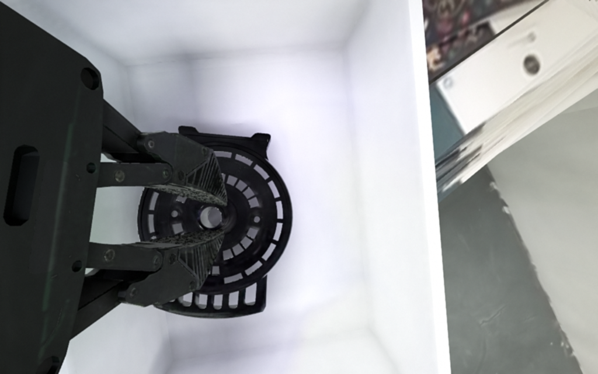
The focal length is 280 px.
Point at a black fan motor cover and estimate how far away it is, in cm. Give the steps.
Location: (255, 151)
Endpoints: (136, 216), (291, 231)
Apparent size = sqrt((291 - 136)^2 + (231 - 216)^2) = 156 px
Physical size ≈ 11.3 cm
Depth = focal length * physical size / apparent size = 280 * 11.3 / 156 = 20.3 cm
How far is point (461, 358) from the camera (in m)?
1.392
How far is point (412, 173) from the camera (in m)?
0.169
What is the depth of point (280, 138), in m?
0.248
